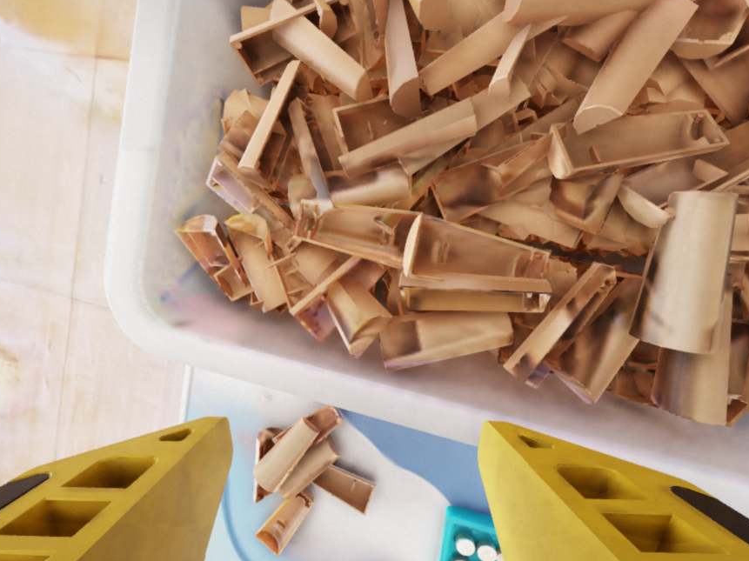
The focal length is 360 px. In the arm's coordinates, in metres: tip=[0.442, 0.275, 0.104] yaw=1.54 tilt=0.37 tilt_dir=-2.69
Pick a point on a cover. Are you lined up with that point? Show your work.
Cover: pixel (270, 469)
Where the gripper would land: (375, 381)
Error right in the image ≈ -0.078 m
Error up in the image ≈ -0.093 m
Image right, in the arm's axes = (cos(yaw), sin(yaw)) = (cos(1.54), sin(1.54)) = (0.031, 1.000)
Image up, in the arm's axes = (-sin(yaw), cos(yaw)) = (-1.000, 0.031)
Move = error right × image right + error up × image up = -0.078 × (0.031, 1.000) + (-0.093) × (-1.000, 0.031) = (0.091, -0.081) m
Goal = tip + move = (0.442, 0.275) + (0.091, -0.081) = (0.533, 0.194) m
Length of the move = √(0.091² + (-0.081)²) = 0.122 m
Lined up (within 0.02 m)? 0.122 ≥ 0.02, so no
